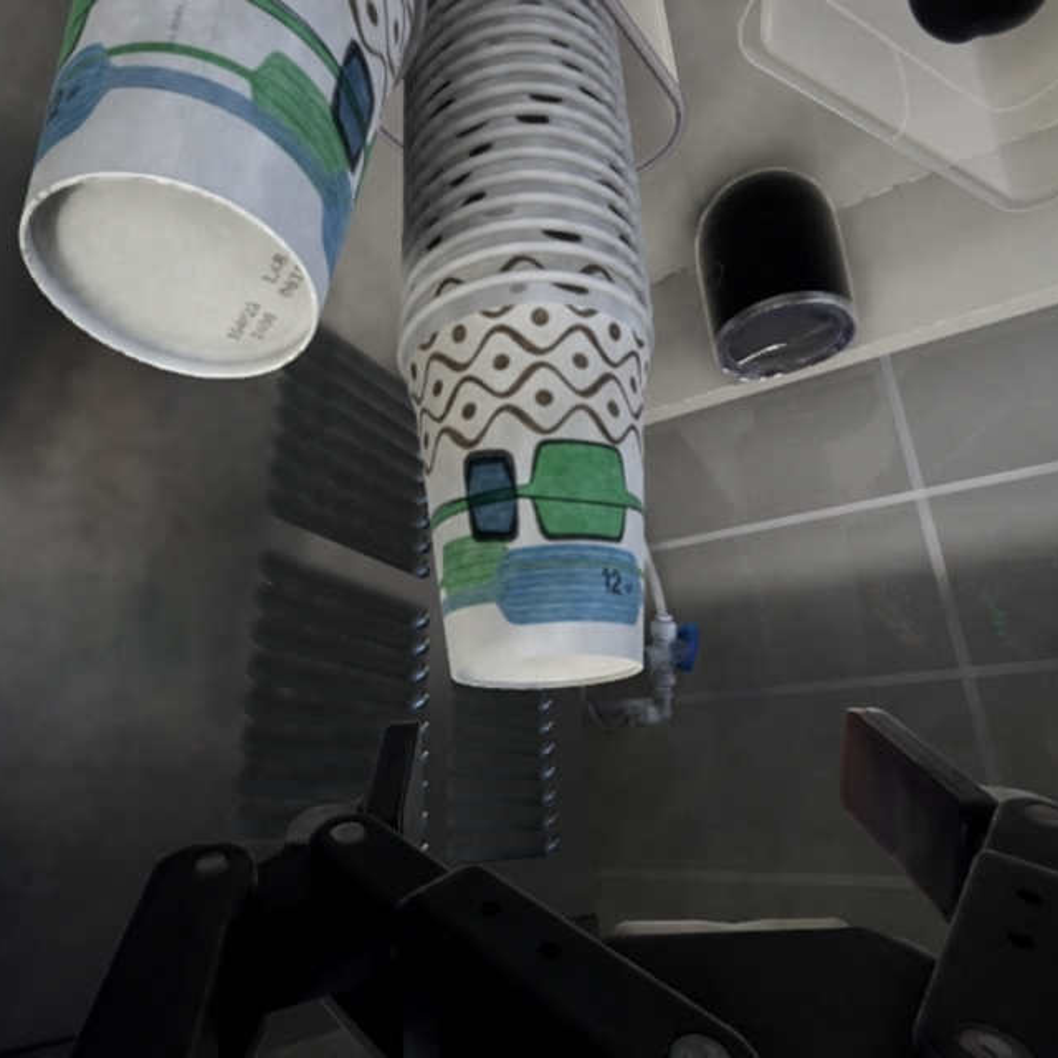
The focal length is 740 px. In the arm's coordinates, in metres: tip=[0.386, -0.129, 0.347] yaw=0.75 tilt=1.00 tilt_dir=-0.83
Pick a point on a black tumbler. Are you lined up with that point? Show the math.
Black tumbler: pixel (792, 225)
Where the gripper would land if it went straight down: above the picture
Error right in the picture ≈ 0.159 m
Error up in the picture ≈ -0.162 m
Picture right, in the arm's axes = (cos(yaw), sin(yaw)) = (cos(0.75), sin(0.75)) = (0.732, 0.682)
Picture up, in the arm's axes = (-sin(yaw), cos(yaw)) = (-0.682, 0.732)
Move = error right · picture right + error up · picture up = 0.159 · (0.732, 0.682) + (-0.162) · (-0.682, 0.732) = (0.227, -0.010) m
Target = tip + move = (0.386, -0.129) + (0.227, -0.010) = (0.613, -0.139) m
Length of the move = √(0.227² + (-0.010)²) = 0.227 m
Lined up (within 0.02 m)? 0.227 ≥ 0.02, so no
